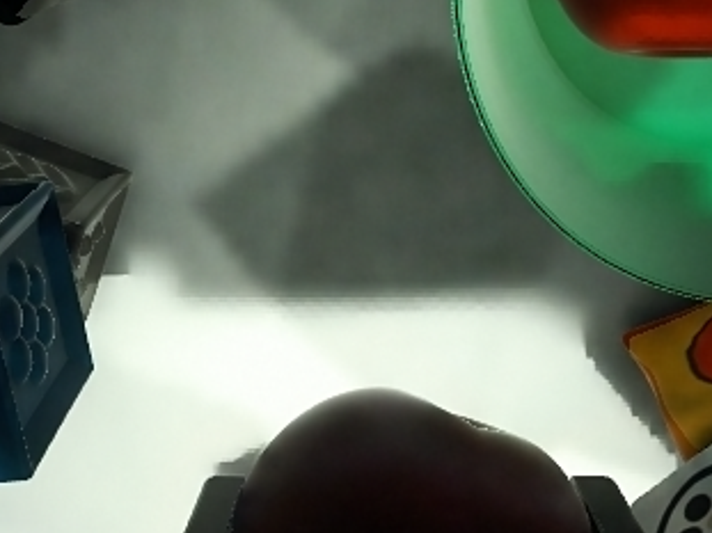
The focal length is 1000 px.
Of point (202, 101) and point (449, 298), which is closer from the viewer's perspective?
point (202, 101)

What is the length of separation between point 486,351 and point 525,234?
4.2 centimetres

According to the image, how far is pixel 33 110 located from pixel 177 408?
0.350 feet

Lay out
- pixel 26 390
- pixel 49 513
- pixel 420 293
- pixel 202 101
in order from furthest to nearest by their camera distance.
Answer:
pixel 49 513, pixel 420 293, pixel 202 101, pixel 26 390

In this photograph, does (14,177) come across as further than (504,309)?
No

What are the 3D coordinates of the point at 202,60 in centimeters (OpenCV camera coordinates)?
(-4.5, -6.0, 29.5)

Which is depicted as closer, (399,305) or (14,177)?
(14,177)

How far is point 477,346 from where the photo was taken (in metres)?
0.325

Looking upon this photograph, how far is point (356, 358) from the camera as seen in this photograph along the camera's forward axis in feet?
1.078

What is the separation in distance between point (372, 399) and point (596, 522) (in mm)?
35

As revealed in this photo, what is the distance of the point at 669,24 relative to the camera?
218 millimetres

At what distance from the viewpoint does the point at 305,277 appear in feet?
1.046

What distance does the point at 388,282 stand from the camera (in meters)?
0.318

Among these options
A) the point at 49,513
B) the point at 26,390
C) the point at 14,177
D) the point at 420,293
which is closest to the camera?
the point at 26,390

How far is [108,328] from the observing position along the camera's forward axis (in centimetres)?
32.8

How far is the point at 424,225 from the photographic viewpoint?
1.020 feet

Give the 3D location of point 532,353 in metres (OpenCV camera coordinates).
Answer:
(0.058, 0.028, 0.326)

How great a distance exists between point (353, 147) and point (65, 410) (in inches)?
4.52

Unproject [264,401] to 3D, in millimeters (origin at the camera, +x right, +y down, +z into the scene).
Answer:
(-31, 45, 336)

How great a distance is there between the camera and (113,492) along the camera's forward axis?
1.151ft

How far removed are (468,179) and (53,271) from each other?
124 millimetres

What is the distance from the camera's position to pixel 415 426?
5.18 inches

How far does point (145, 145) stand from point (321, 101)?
2.17 inches
